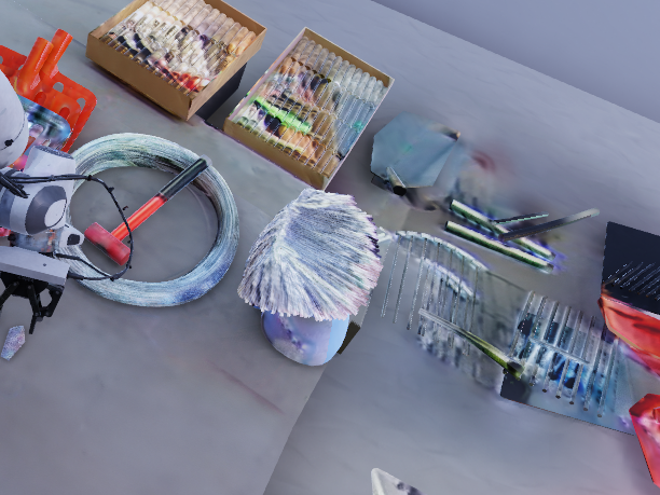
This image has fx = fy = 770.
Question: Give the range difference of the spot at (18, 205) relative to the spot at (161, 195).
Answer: -0.48 m

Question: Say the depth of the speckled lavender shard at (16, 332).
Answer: 1.45 m

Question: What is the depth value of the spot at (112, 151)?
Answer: 1.73 m

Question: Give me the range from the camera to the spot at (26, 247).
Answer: 1.33 m

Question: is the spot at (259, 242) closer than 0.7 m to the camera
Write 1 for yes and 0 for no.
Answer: 0

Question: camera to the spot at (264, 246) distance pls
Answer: 1.50 m

